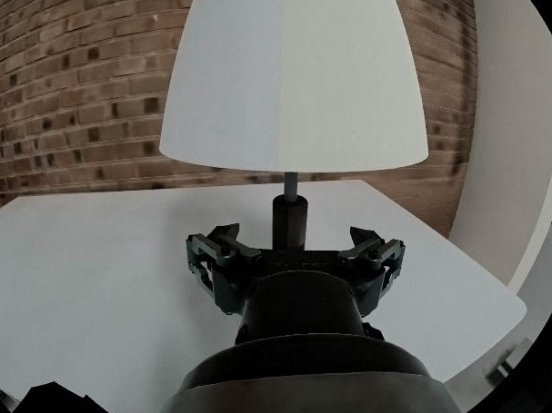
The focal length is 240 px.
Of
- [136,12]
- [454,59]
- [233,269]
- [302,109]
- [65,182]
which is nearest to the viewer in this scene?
[302,109]

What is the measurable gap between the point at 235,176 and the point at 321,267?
1.970 ft

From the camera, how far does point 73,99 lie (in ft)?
1.59

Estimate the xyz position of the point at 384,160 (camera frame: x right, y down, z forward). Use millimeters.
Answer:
(52, -22, 107)

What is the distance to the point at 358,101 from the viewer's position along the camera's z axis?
0.320ft

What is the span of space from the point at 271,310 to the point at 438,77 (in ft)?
3.35

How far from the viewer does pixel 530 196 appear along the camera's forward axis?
1.872 feet

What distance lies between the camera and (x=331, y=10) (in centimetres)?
8.6

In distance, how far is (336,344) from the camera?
40 millimetres

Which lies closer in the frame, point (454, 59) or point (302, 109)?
point (302, 109)

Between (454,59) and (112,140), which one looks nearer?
(112,140)

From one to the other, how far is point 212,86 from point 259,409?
0.395 feet

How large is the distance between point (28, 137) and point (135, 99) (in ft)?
1.49

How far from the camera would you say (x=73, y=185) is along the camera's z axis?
590 millimetres

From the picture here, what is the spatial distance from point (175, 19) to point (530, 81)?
125.8 centimetres

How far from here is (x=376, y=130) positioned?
4.03 inches

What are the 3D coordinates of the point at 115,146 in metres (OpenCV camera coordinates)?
(-0.466, -0.163, 0.578)

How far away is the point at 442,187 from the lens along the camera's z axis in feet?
2.95

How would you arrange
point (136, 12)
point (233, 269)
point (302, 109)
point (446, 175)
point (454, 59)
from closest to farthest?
point (302, 109)
point (233, 269)
point (136, 12)
point (454, 59)
point (446, 175)

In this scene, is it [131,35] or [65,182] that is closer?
[131,35]

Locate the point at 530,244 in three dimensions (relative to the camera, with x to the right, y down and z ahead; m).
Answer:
(1.052, 0.193, 0.599)

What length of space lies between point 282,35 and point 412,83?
0.269 ft

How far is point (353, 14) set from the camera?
8.8 centimetres
